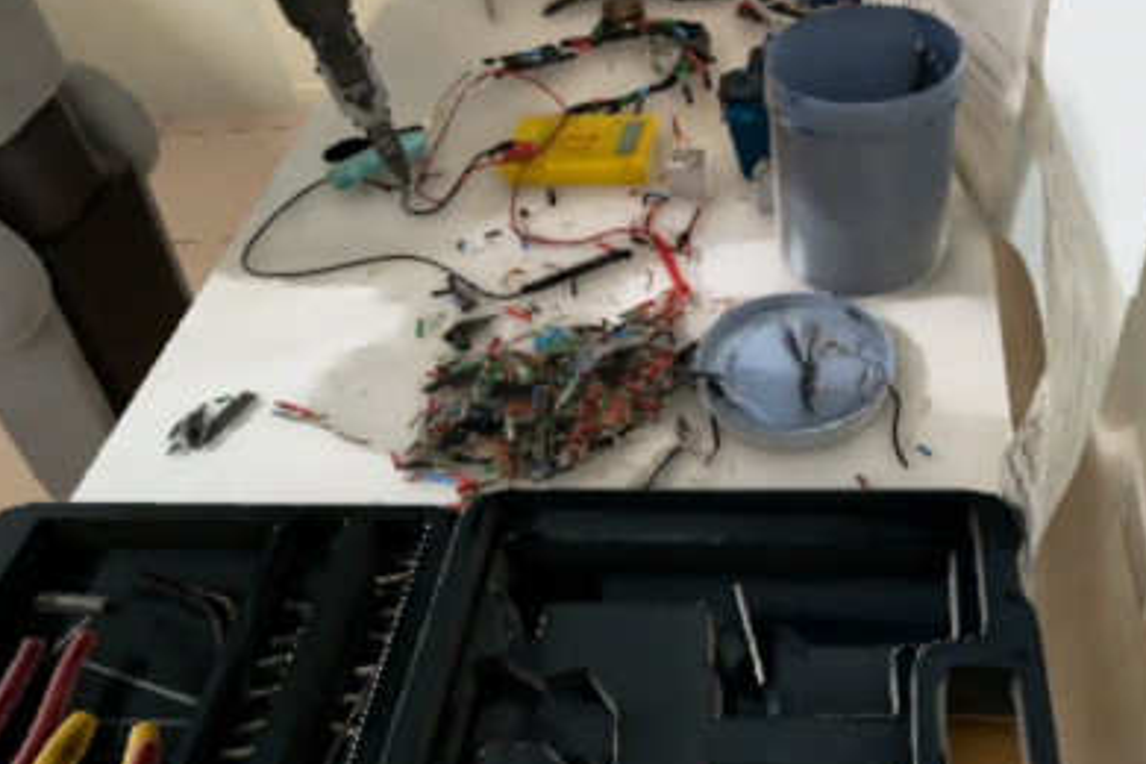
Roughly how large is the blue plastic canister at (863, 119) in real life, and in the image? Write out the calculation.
Actual size ~ 20.6 cm
Opposite edges: (863, 2), (863, 296)
Apparent size = 296 - 2 = 294 px
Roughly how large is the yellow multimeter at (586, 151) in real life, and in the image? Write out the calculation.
Actual size ~ 13.7 cm
Opposite edges: (494, 151), (654, 151)
Apparent size = 654 - 494 = 160 px
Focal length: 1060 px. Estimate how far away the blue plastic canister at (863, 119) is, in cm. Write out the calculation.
Depth = focal length * actual size / apparent size = 1060 * 20.6 / 294 = 74.3 cm
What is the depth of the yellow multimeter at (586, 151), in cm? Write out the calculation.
Depth = focal length * actual size / apparent size = 1060 * 13.7 / 160 = 90.8 cm
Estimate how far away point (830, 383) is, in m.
0.727
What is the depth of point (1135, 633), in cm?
66.7
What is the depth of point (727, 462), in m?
0.694
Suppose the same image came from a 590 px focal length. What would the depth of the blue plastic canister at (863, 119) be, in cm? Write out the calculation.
Depth = focal length * actual size / apparent size = 590 * 20.6 / 294 = 41.3 cm
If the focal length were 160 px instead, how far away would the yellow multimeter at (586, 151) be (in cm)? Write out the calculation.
Depth = focal length * actual size / apparent size = 160 * 13.7 / 160 = 13.7 cm
